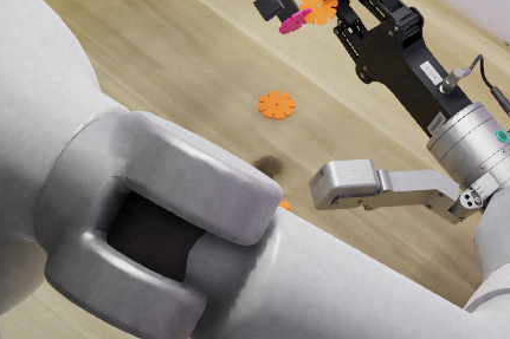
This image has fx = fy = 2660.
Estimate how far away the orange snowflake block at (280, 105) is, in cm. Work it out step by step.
Physical size: about 3.2 cm
Edge pixels: (257, 105), (294, 105)
Apparent size = 294 - 257 = 37 px
Distance from the camera = focal length * physical size / apparent size = 2660 * 3.2 / 37 = 230.1 cm
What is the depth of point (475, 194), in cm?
207.0
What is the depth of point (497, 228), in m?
1.973
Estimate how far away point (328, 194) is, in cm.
201.9
